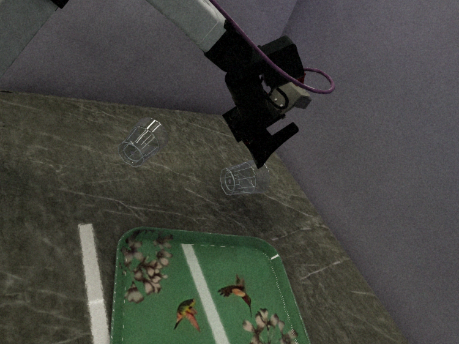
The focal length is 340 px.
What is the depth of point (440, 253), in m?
0.596
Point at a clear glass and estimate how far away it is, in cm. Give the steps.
Location: (234, 179)
Edge pixels: (220, 180), (269, 175)
Apparent size = sqrt((269 - 220)^2 + (180 - 175)^2) = 49 px
True size: about 11.5 cm
Depth = focal length * true size / apparent size = 340 * 11.5 / 49 = 79.8 cm
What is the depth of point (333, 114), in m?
0.818
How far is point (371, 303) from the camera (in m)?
0.683
